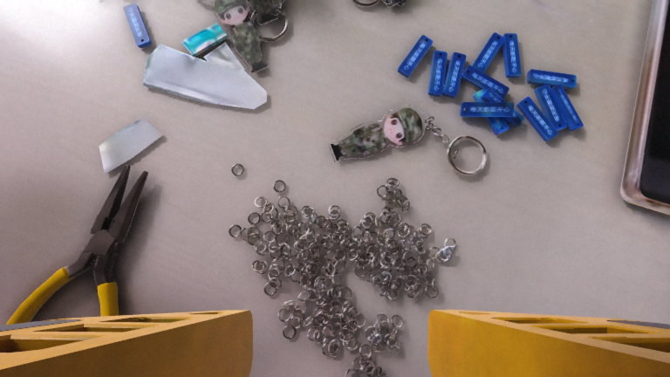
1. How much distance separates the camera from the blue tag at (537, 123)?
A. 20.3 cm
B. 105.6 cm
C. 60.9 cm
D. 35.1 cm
A.
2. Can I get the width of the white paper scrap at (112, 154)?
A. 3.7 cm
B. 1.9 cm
B.
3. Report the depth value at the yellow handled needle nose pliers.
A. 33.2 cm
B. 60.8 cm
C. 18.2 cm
C.
